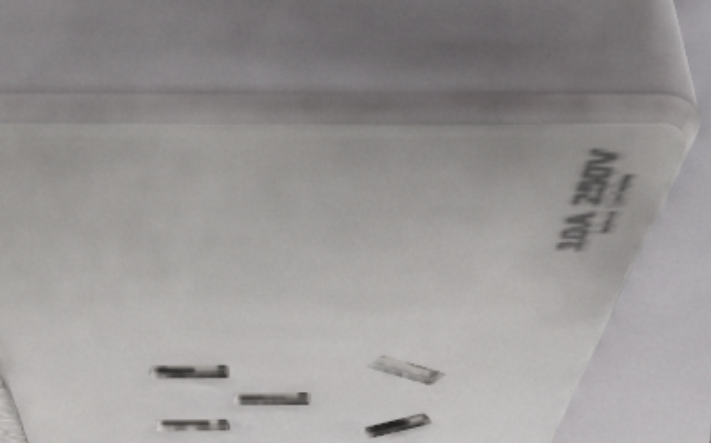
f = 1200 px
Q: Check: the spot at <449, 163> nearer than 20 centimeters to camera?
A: Yes
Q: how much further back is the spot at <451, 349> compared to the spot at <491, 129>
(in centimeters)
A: 2.9
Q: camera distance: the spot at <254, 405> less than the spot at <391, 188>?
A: No
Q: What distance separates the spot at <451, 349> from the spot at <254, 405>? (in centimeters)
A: 2.4
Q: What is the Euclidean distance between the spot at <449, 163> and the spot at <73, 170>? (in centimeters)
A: 3.1
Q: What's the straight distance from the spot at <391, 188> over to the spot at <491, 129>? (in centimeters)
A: 1.1
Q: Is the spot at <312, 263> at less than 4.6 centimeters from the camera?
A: No
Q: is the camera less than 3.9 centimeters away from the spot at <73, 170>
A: No
